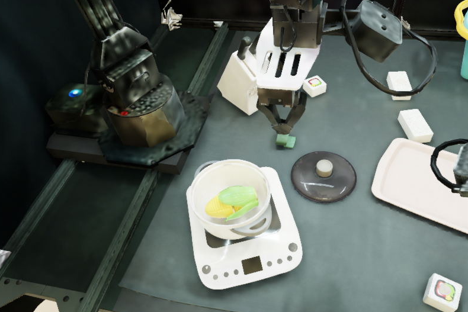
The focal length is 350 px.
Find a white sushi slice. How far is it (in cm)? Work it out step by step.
Location: (439, 295)
Edges: (436, 308), (449, 279)
Size in the image = √((449 - 436)² + (308 - 279)²) = 32 px
Physical size ≈ 4.2 cm
Depth = focal length × physical size / size in the image = 350 × 4.2 / 32 = 45.9 cm
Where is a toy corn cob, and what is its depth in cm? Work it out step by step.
Location: (236, 195)
Edges: (218, 197), (255, 196)
Size in the image = √((255 - 218)² + (197 - 196)²) = 37 px
Physical size ≈ 5.7 cm
Depth = focal length × physical size / size in the image = 350 × 5.7 / 37 = 53.9 cm
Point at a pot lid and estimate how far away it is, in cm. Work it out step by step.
Location: (321, 178)
Edges: (291, 177), (356, 177)
Size in the image = 356 - 291 = 65 px
Physical size ≈ 11.4 cm
Depth = focal length × physical size / size in the image = 350 × 11.4 / 65 = 61.4 cm
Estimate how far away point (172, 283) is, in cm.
51.4
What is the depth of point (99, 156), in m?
0.636
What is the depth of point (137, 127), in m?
0.597
